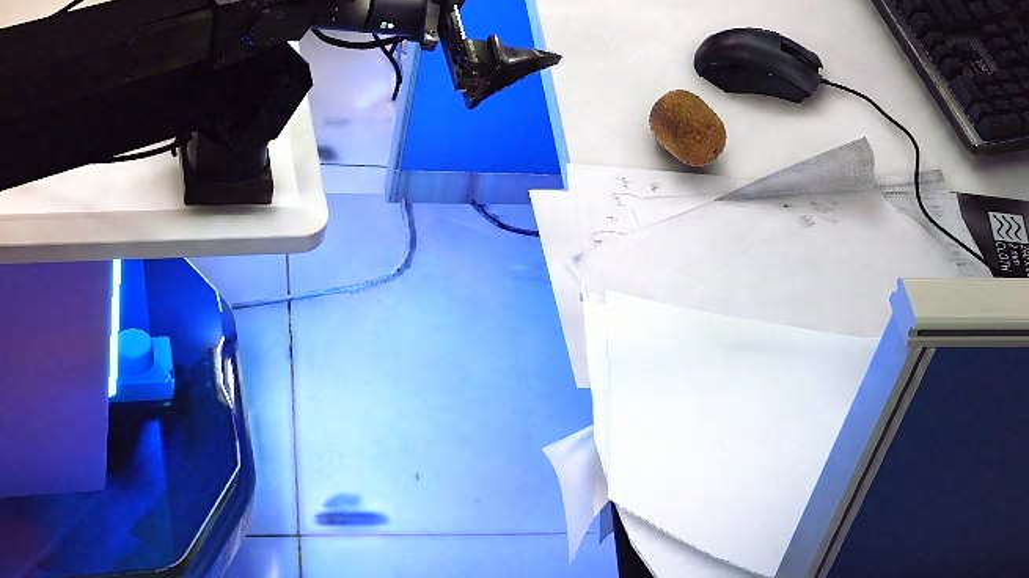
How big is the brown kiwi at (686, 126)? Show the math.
Actual span ≈ 7.0 cm
Endpoints: (657, 100), (719, 156)
Apparent span = sqrt((719 - 657)^2 + (156 - 100)^2) = 84 px
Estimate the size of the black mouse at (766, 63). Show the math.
Actual span ≈ 11.2 cm
Endpoints: (696, 53), (818, 72)
Apparent span = sqrt((818 - 696)^2 + (72 - 53)^2) = 123 px
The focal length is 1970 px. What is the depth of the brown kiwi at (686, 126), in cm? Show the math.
Distance from the camera = focal length * actual span / apparent span = 1970 * 7.0 / 84 = 164.2 cm
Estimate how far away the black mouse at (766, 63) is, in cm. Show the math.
Distance from the camera = focal length * actual span / apparent span = 1970 * 11.2 / 123 = 179.4 cm
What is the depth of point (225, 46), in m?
1.405
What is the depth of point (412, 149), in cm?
255.9
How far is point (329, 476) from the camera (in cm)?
230.0
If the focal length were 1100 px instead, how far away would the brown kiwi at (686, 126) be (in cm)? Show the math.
Distance from the camera = focal length * actual span / apparent span = 1100 * 7.0 / 84 = 91.7 cm
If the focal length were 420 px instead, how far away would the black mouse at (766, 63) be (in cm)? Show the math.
Distance from the camera = focal length * actual span / apparent span = 420 * 11.2 / 123 = 38.2 cm
